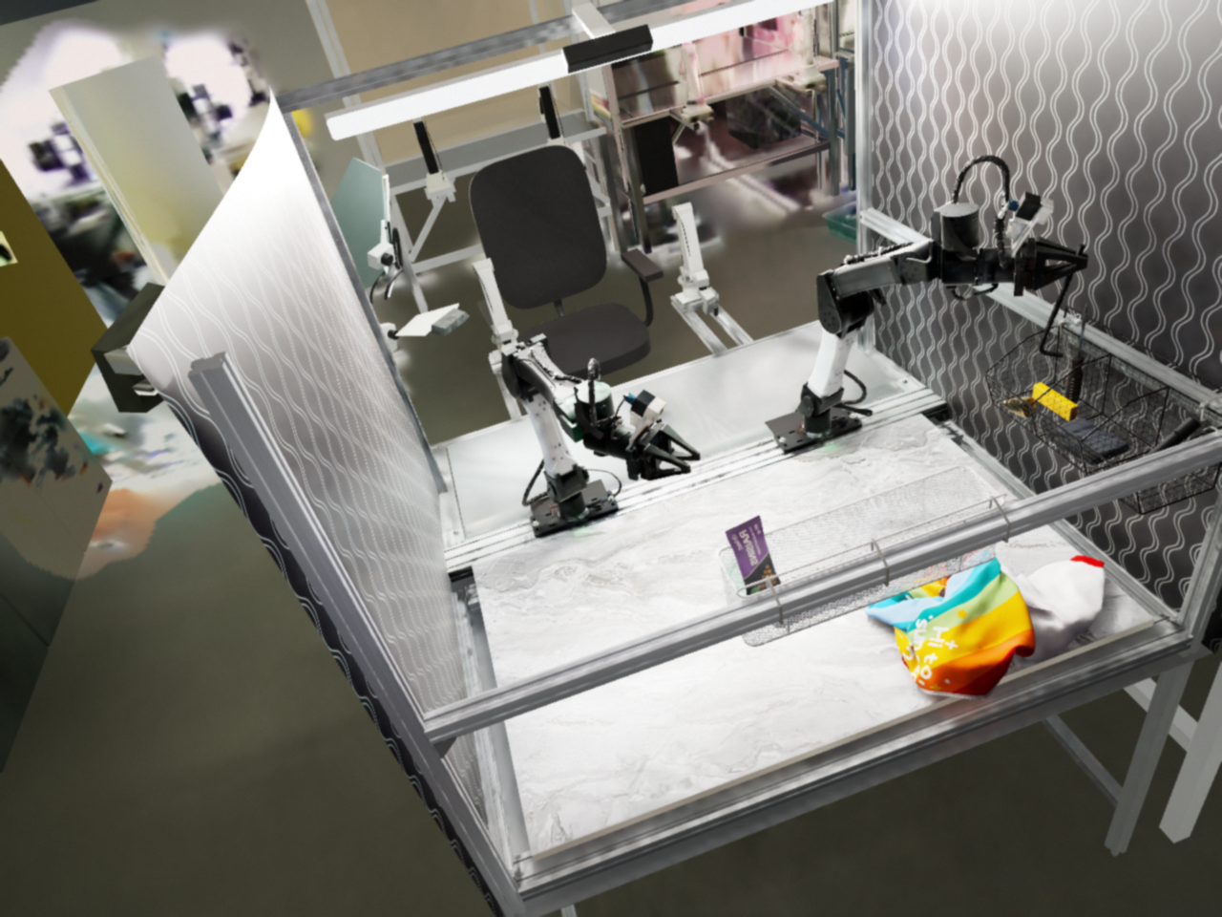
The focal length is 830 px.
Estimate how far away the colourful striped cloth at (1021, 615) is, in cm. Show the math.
True size: about 38.3 cm
Edge pixels: (903, 661), (1105, 583)
Size in pixels = sqrt((1105 - 903)^2 + (661 - 583)^2) = 217 px
Distance = focal length * true size / size in pixels = 830 * 38.3 / 217 = 146.5 cm
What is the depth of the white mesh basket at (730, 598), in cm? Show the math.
True size: about 38.8 cm
Edge pixels: (726, 602), (1005, 502)
Size in pixels = sqrt((1005 - 726)^2 + (602 - 502)^2) = 296 px
Distance = focal length * true size / size in pixels = 830 * 38.8 / 296 = 108.8 cm
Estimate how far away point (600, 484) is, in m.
1.961
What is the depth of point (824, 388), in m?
1.802
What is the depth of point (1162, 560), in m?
1.434
